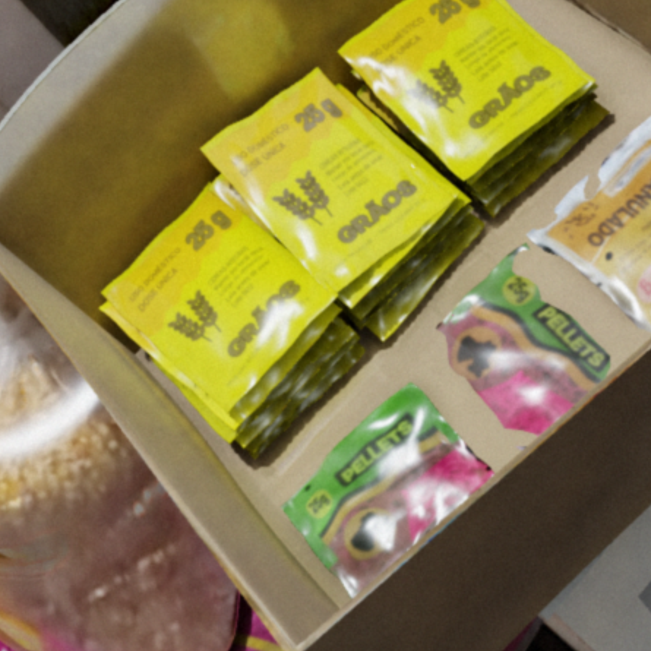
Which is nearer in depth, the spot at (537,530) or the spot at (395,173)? the spot at (537,530)
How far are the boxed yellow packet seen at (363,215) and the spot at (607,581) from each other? about 22.2 centimetres
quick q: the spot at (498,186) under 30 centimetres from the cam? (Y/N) N
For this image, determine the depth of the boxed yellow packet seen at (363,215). about 62.6 centimetres
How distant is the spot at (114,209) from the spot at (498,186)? about 19.2 centimetres
